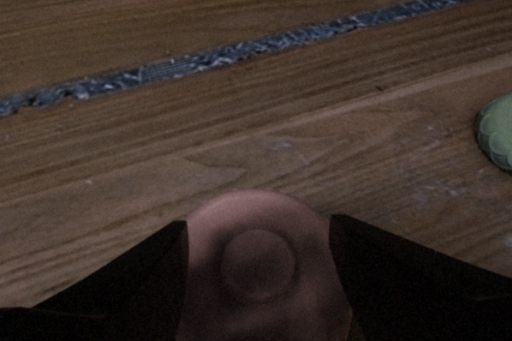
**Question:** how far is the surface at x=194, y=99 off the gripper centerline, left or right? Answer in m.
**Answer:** left by 0.031 meters

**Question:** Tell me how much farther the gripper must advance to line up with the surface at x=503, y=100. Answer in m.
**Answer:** around 0.129 meters

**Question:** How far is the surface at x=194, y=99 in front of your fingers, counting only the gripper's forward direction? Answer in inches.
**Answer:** around 6.1 inches

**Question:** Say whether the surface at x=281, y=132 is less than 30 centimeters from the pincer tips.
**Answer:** yes

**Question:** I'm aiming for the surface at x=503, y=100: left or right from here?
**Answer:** right

